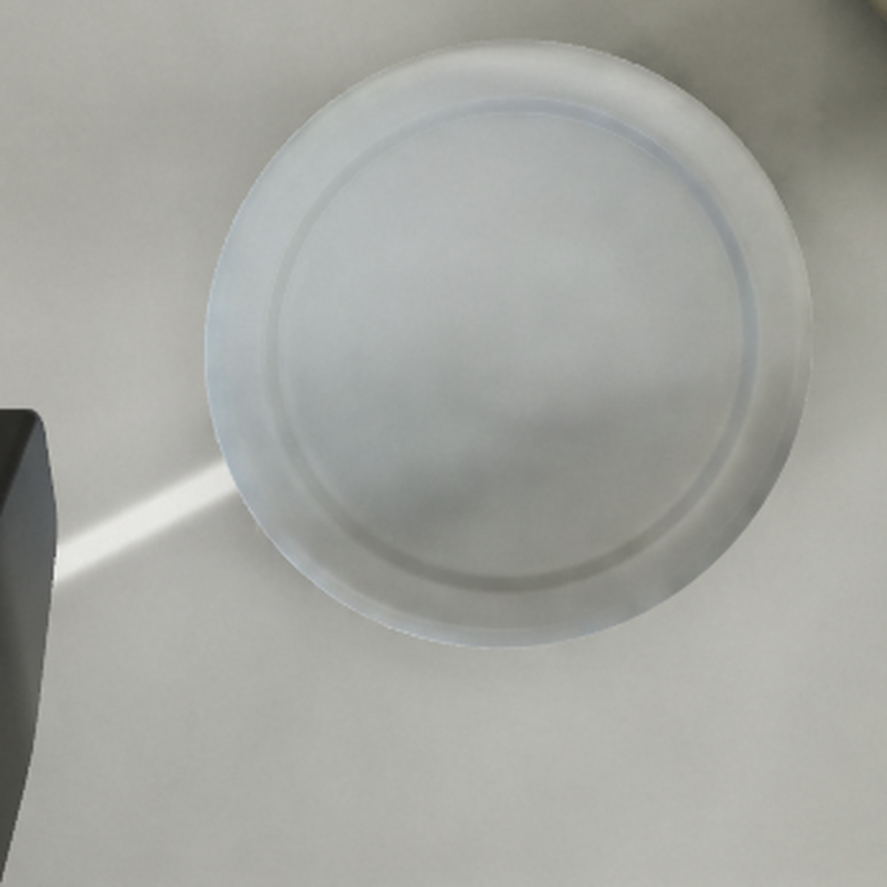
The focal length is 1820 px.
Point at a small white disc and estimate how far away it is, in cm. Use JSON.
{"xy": [458, 356], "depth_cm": 12.3}
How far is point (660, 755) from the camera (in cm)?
16.9
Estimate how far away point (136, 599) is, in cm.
16.8
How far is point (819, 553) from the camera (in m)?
0.169
